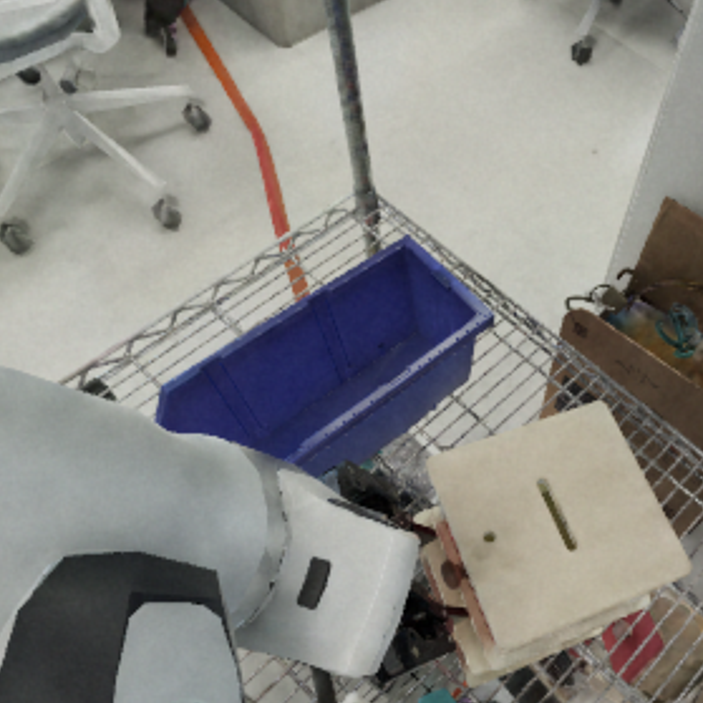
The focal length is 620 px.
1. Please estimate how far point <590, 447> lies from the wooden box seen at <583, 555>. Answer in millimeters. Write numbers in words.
eighty-six millimetres
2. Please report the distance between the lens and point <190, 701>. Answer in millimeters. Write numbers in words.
one hundred seventy-eight millimetres
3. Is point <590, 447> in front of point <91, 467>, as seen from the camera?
no
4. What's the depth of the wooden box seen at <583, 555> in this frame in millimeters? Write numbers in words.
three hundred eighty-three millimetres
